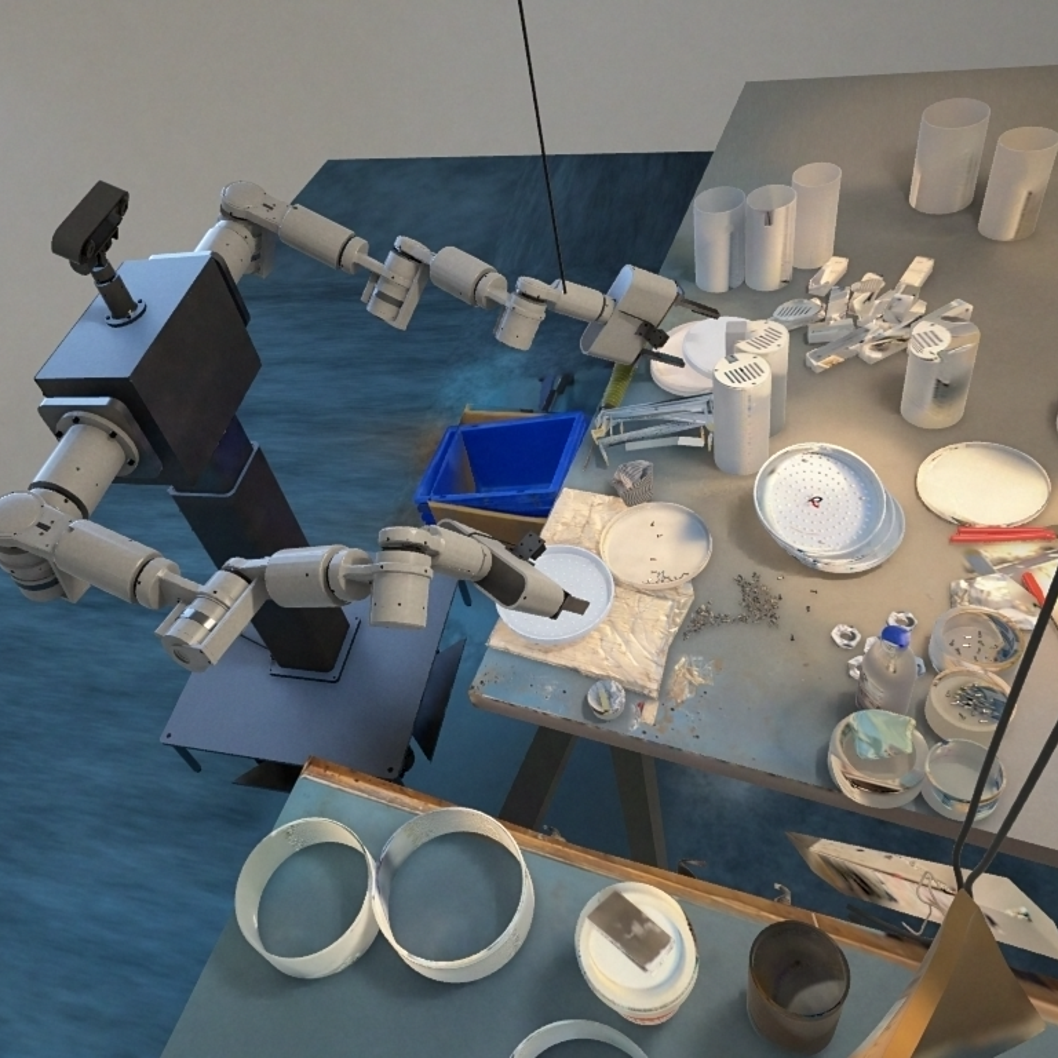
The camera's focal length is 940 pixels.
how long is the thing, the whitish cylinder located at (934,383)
0.6ft
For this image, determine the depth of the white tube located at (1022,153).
5.2ft
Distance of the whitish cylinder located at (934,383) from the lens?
4.6ft
